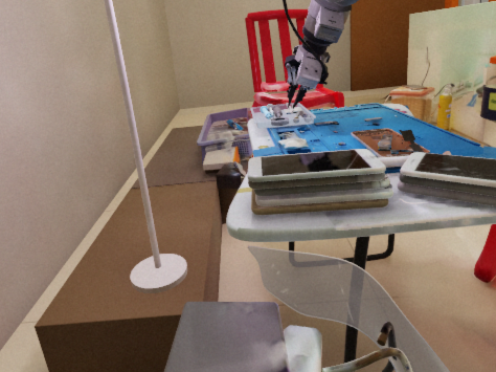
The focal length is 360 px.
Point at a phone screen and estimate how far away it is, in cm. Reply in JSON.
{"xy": [340, 158], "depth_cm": 43.7}
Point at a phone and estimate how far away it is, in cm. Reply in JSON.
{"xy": [374, 183], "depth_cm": 40.5}
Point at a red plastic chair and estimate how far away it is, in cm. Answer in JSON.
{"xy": [266, 43], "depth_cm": 158.6}
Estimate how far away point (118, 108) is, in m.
1.787
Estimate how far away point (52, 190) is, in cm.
112.6
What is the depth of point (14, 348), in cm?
84.3
